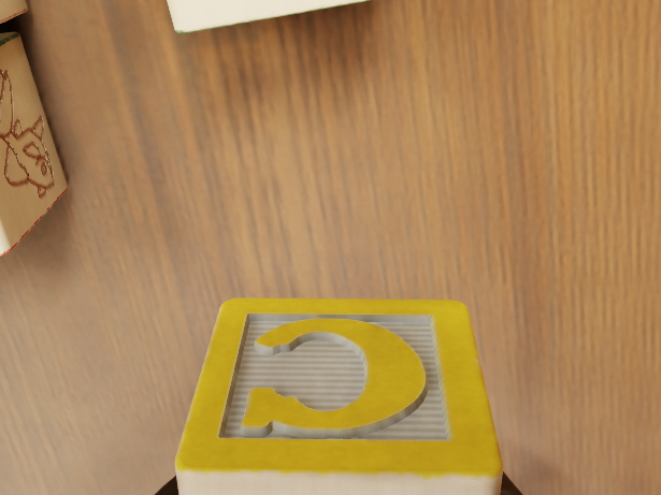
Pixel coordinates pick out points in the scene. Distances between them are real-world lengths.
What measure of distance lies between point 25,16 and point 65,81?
13 millimetres

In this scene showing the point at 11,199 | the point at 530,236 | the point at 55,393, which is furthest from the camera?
the point at 55,393

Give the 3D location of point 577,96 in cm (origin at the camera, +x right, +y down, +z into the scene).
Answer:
(4.4, -2.7, 14.1)

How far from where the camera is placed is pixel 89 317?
169 millimetres

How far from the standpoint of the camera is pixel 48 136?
0.147 meters

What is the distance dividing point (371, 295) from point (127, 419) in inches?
2.58

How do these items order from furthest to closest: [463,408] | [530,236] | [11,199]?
[530,236], [11,199], [463,408]

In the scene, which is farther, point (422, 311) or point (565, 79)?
point (565, 79)

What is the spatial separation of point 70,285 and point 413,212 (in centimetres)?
7.3

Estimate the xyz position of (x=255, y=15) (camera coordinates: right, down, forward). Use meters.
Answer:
(-0.010, -0.032, 0.108)

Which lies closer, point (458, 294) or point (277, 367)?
point (277, 367)

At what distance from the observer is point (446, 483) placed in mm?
69

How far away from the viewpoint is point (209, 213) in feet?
0.511

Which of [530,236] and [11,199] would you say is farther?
[530,236]

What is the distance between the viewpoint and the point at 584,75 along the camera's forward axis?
0.139m

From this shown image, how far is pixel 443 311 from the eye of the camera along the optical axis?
0.303 ft

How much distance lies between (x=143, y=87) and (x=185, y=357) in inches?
2.37

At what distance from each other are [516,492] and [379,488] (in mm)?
20

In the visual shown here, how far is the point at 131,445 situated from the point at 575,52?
5.10 inches

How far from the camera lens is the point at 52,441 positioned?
186 millimetres

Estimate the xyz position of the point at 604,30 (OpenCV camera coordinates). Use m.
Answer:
(0.047, -0.037, 0.135)

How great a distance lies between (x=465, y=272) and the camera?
158mm

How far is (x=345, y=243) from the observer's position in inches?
6.18
